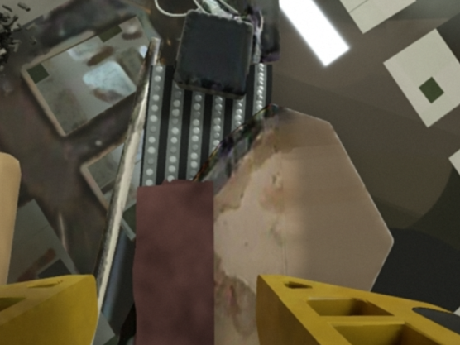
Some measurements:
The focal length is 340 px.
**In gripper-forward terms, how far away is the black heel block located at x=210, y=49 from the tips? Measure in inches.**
2.5 inches in the pointing direction.

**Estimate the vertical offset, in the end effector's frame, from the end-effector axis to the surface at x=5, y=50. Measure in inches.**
The gripper should go 2.5 inches up.

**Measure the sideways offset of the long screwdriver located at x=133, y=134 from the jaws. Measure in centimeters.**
Something like 2.2 centimeters left.

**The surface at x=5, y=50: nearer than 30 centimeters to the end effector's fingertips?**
yes

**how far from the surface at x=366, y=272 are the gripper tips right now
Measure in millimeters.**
Distance is 94 millimeters.

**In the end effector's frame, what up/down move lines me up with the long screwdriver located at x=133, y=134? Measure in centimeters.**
Move the gripper 2.9 centimeters up.

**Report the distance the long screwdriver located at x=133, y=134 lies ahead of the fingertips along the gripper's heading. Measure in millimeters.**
65 millimeters more.

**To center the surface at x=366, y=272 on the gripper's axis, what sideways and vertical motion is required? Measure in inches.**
It's 2.9 inches right and 1.1 inches down in the gripper's frame.

